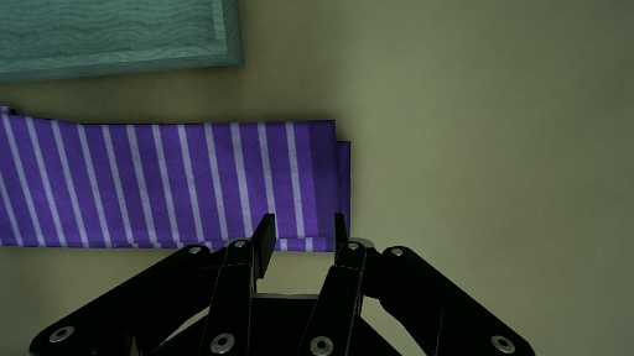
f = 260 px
From the camera's point of view, which is nearer: point (323, 178) or point (94, 343)?
a) point (323, 178)
b) point (94, 343)
b
Checking: how far is point (94, 343) from point (149, 298)?
a) 0.9 inches
b) 1.4 inches
a
Distance between point (520, 176) and point (323, 178) please
a) 4.9 inches
b) 7.1 inches
c) 10.4 inches
b
What's the z-distance of point (466, 127) from the camera?
a) 9.4 inches
b) 19.8 inches
a
Please compare point (125, 59) and point (149, 298) and say which is nearer to the camera.
a) point (125, 59)
b) point (149, 298)
b
Please determine how far apart point (466, 127) and point (125, 59) are.
a) 23.3 inches
b) 5.7 inches
c) 47.2 inches
d) 11.5 inches
d
is point (274, 59) further away than 20 inches from cam
a) No
b) Yes
a
Point (520, 176) — depth?
a) 6.7 inches
b) 9.6 inches
b
